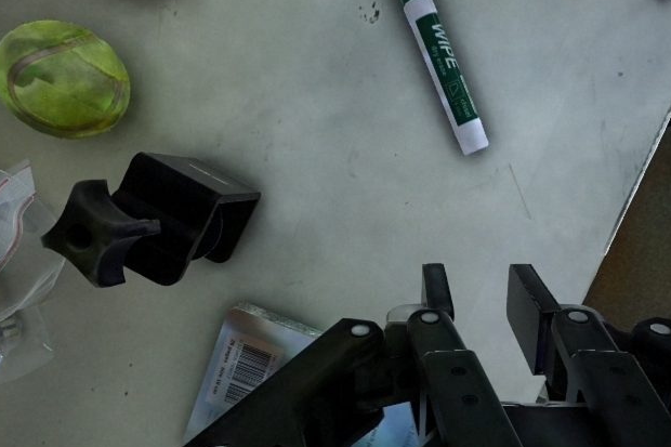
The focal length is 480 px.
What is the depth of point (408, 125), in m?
0.291
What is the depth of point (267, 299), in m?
0.309
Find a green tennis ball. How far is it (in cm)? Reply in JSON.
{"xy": [43, 83], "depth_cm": 23.8}
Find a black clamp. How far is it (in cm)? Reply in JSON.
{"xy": [168, 217], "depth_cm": 23.2}
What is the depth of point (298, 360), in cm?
10.7
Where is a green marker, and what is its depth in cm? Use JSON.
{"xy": [468, 123], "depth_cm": 27.3}
